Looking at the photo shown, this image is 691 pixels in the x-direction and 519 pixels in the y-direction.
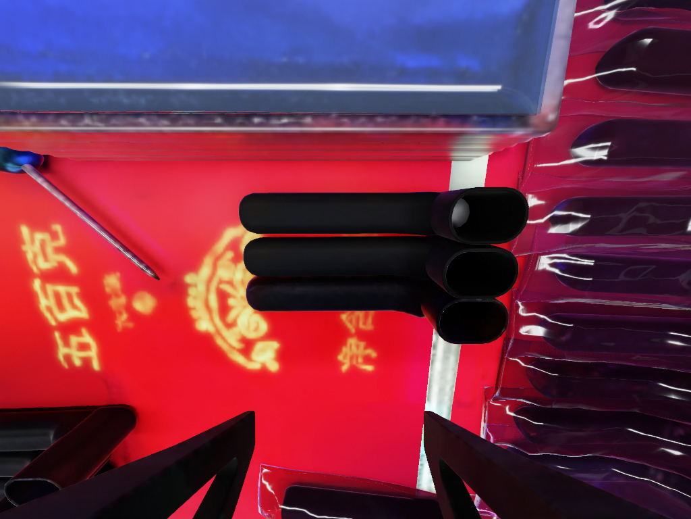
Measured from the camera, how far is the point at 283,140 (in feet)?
0.30

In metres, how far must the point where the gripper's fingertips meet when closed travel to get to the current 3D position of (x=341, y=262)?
0.07

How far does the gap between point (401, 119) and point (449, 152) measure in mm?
46

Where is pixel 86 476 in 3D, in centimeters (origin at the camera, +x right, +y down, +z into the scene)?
(-15.5, 13.0, 14.0)

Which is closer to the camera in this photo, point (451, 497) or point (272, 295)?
point (451, 497)

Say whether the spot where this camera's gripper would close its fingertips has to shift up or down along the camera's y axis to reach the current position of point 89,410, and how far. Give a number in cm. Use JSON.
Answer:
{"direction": "down", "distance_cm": 4.6}

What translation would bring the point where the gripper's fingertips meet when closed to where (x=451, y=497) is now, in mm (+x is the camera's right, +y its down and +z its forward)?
(33, 5, -21)

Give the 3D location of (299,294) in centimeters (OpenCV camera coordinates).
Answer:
(-2.7, 2.0, 13.6)

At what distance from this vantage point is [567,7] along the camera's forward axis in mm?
74

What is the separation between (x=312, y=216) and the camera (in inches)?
4.96

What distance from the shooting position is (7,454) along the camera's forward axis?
16.5 cm

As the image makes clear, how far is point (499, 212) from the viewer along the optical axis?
0.366 ft

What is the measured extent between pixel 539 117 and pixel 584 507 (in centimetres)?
10.3

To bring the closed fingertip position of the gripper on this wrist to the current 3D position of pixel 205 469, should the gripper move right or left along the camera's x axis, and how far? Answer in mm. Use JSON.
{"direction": "left", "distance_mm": 33}

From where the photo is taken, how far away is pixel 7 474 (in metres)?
0.17

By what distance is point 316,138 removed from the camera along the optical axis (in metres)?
0.09

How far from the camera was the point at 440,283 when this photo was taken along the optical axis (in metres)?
0.11

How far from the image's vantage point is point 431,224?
0.12m

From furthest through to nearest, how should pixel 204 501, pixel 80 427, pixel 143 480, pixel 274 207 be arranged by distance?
pixel 80 427, pixel 274 207, pixel 204 501, pixel 143 480

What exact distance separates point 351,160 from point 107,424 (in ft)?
0.78

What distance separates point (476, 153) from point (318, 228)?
8.8cm

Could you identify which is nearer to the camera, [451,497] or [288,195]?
[451,497]

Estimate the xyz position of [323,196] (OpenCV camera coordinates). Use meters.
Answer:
(-0.012, -0.033, 0.125)

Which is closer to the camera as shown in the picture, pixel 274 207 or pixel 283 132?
pixel 283 132

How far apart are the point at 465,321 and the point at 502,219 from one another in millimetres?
55

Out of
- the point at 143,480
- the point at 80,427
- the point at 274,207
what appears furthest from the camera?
the point at 80,427

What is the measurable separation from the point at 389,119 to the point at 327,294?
92 mm
